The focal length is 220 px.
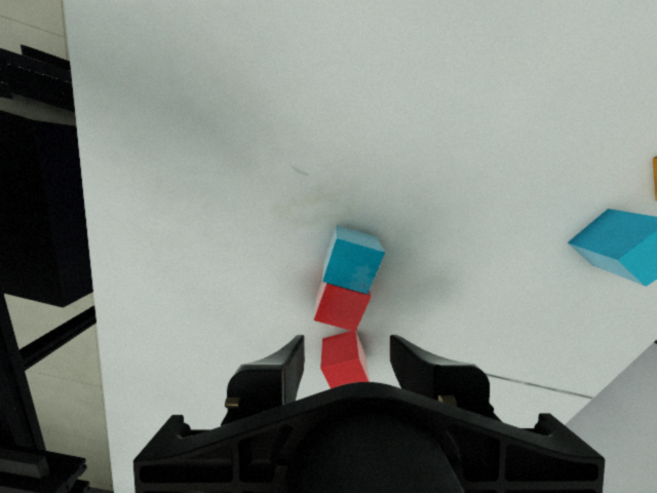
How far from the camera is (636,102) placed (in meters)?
0.16

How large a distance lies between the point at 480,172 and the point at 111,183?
31.9cm

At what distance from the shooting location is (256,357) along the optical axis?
26.3 centimetres

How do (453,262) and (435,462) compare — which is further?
(453,262)

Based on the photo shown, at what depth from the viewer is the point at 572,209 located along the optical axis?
0.19m

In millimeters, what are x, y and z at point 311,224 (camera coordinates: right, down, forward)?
(-16, -20, 203)

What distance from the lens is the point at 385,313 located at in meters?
0.24

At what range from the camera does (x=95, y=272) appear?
0.23 m

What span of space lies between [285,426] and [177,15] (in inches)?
9.95

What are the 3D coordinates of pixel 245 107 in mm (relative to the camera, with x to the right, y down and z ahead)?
(-64, -108, 171)

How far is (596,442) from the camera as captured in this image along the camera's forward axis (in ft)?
0.85

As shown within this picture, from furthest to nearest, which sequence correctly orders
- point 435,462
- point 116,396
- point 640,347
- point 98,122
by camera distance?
point 116,396, point 640,347, point 98,122, point 435,462

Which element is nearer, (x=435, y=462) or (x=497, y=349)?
(x=435, y=462)

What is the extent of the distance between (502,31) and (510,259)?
17.9cm

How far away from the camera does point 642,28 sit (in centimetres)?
14.9

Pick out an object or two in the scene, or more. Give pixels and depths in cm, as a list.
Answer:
- blue block (346, 257): 17.1 cm

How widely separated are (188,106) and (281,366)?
199mm

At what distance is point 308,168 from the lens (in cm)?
18.6
